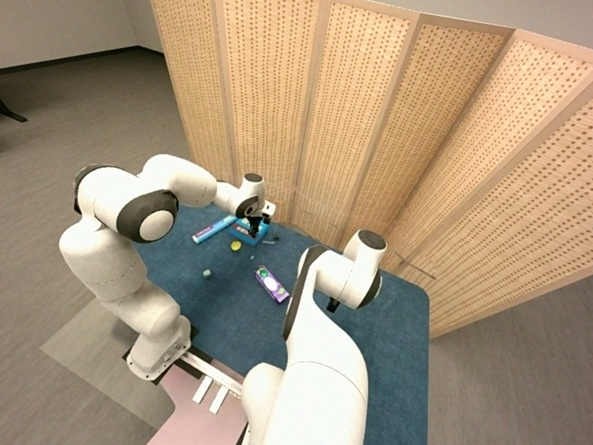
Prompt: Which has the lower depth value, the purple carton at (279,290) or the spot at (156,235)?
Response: spot at (156,235)

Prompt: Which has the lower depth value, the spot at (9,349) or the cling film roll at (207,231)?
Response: cling film roll at (207,231)

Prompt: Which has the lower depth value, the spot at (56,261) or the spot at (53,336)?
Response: spot at (53,336)

